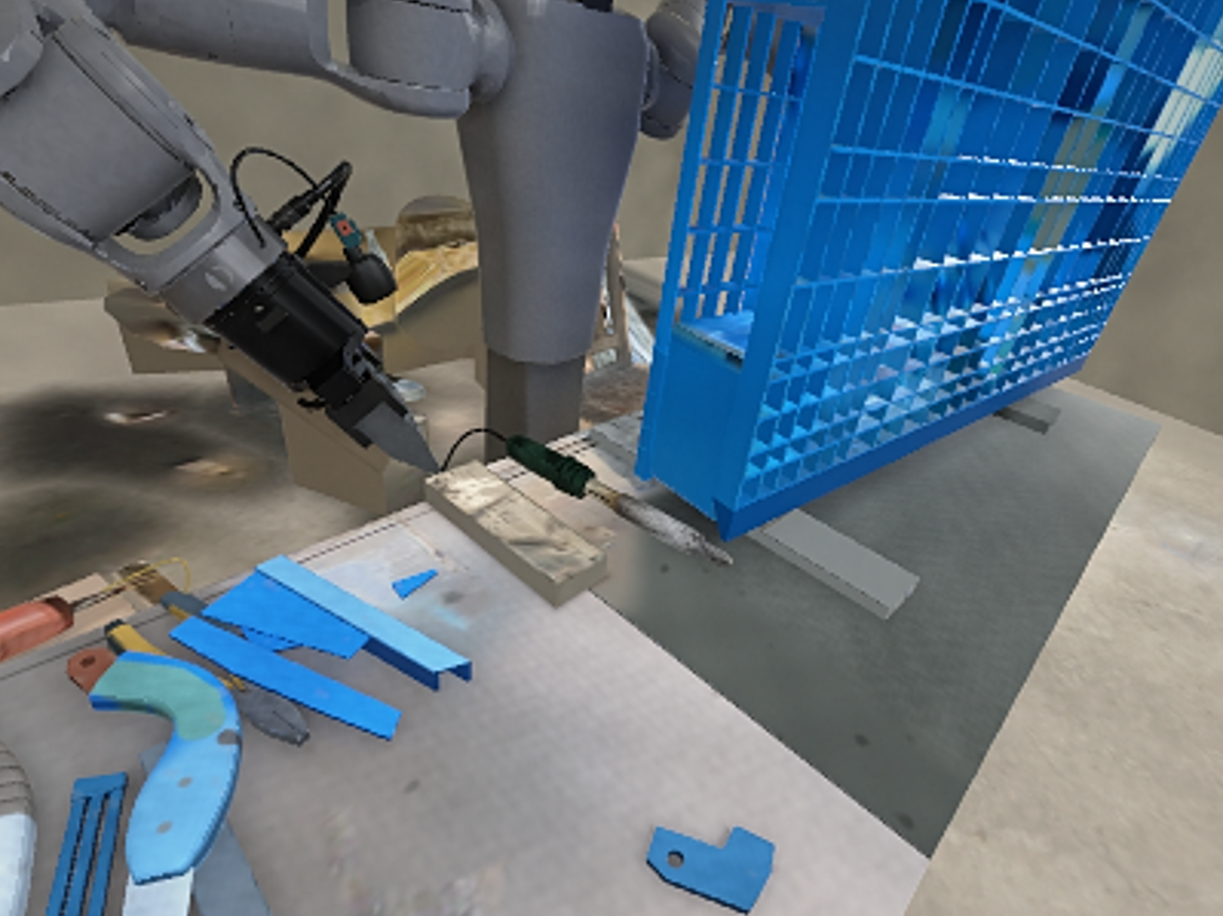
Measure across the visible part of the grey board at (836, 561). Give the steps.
Actual span ≈ 16.9 cm
Edge pixels: (766, 521), (903, 599)
Apparent span = √((903 − 766)² + (599 − 521)²) = 158 px
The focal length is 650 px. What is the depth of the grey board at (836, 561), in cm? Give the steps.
Distance = focal length × actual span ÷ apparent span = 650 × 16.9 ÷ 158 = 69.5 cm
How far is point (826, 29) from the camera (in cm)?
47.9
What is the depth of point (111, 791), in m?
0.415
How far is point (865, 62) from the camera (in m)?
0.484
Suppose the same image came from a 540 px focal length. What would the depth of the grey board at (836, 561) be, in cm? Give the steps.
Distance = focal length × actual span ÷ apparent span = 540 × 16.9 ÷ 158 = 57.8 cm
